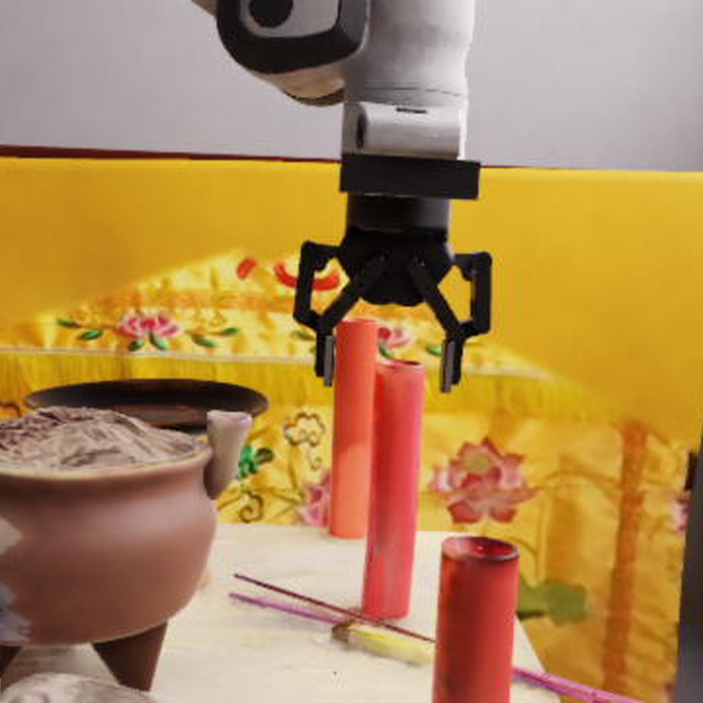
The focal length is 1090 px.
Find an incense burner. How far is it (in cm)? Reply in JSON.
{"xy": [106, 561], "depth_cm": 58.4}
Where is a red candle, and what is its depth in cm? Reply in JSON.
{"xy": [389, 428], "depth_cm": 78.4}
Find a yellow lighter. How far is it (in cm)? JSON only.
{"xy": [373, 635], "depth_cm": 74.1}
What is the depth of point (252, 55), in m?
0.751
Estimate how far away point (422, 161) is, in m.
0.705
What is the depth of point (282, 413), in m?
1.282
